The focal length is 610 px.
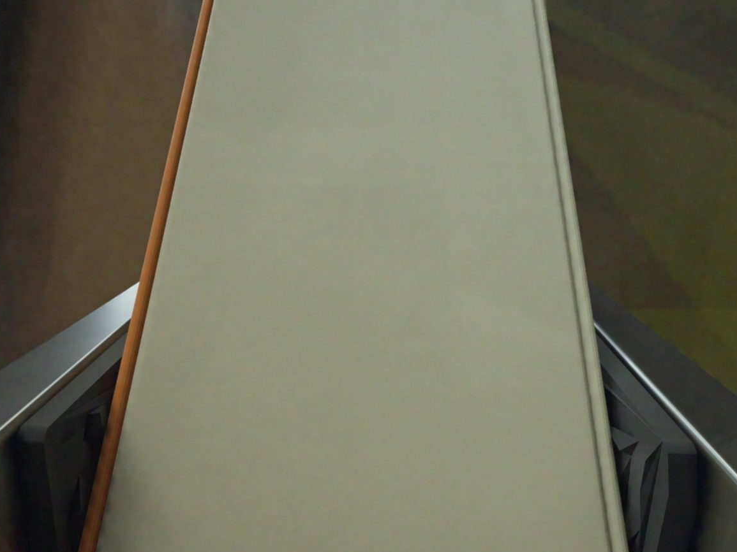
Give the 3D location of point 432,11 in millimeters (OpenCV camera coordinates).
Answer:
(7, -31, 71)

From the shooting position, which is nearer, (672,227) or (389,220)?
(389,220)

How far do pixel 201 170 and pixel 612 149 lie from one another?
6.75 inches

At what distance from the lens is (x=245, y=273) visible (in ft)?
0.18

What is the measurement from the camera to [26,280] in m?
0.15

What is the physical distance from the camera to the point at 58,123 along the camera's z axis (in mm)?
156

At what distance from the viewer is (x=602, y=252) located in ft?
0.65

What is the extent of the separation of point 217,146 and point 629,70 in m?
0.18

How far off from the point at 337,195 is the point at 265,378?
19 millimetres

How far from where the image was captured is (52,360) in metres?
0.05

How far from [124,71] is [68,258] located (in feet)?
0.18

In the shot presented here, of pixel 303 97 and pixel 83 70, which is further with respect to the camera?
pixel 83 70

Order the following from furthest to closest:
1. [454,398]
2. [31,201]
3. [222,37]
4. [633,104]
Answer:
[633,104], [31,201], [222,37], [454,398]

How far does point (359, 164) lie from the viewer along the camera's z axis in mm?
61

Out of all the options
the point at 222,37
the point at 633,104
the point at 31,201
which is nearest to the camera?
the point at 222,37

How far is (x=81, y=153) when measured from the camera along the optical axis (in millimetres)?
159

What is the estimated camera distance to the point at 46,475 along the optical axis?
1.66 inches

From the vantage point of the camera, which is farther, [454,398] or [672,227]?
[672,227]

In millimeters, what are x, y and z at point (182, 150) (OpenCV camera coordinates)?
(-19, -13, 62)

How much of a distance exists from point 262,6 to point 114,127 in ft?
0.36

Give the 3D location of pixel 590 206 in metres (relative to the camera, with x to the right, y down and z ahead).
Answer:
(0.072, -0.023, 0.196)

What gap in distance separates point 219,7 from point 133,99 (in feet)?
0.36

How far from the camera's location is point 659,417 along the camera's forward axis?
0.146 feet
